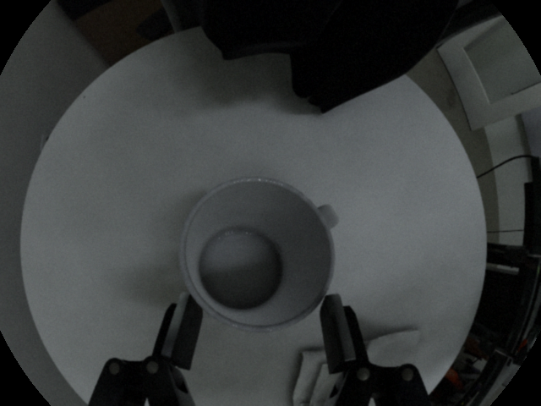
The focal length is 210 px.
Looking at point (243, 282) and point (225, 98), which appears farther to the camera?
point (225, 98)

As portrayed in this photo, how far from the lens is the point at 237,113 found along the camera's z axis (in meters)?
0.204

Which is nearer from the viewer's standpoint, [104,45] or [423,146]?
[423,146]

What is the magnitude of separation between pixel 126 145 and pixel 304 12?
0.720 ft

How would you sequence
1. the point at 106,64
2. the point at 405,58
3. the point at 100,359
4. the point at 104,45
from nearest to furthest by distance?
the point at 405,58 → the point at 100,359 → the point at 104,45 → the point at 106,64

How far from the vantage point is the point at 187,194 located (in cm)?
19.6

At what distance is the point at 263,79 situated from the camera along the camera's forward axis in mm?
209

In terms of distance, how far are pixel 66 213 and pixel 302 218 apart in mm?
293

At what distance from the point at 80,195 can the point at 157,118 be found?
141mm

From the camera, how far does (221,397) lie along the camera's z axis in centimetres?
18.6

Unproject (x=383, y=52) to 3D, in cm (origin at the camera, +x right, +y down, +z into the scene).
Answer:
(8.5, -11.3, 10.9)

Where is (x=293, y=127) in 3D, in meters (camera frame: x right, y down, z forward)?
(0.025, -0.081, 0.210)

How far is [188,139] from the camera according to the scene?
198mm

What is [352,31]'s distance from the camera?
0.094m

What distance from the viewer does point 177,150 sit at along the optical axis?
0.644 ft

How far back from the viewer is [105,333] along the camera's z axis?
0.570 ft

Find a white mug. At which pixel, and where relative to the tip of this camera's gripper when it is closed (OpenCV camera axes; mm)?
(231, 255), offset (-30, -2, 77)

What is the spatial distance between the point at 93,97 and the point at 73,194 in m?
0.137
